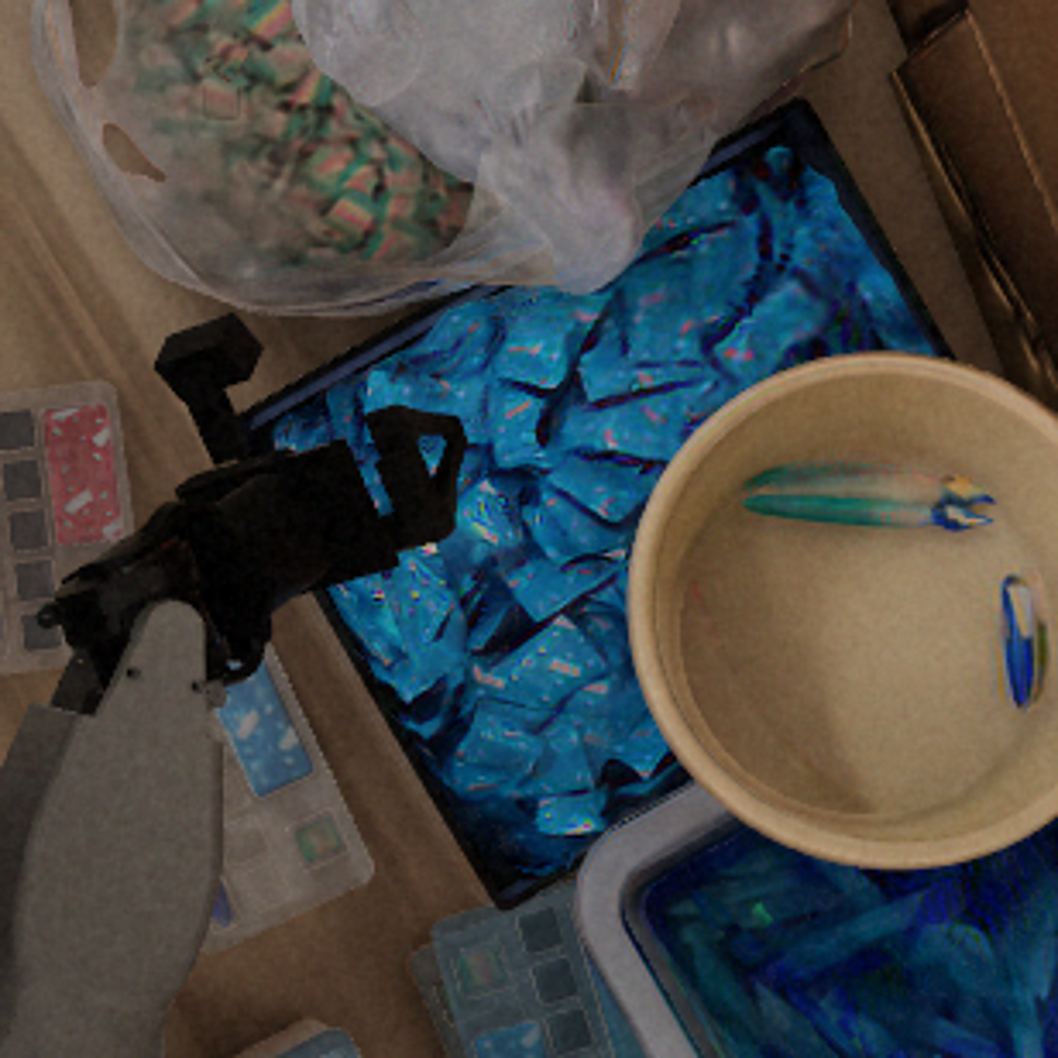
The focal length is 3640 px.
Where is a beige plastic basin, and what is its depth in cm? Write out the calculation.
Location: (836, 688)
Edge pixels: (889, 351), (889, 868)
Size in pixels = 868 - 351 = 517 px
True size: about 25.8 cm
Depth = focal length * true size / size in pixels = 3640 * 25.8 / 517 = 181.6 cm
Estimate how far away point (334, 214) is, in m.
2.00
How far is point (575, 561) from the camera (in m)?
1.90
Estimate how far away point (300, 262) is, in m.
1.99
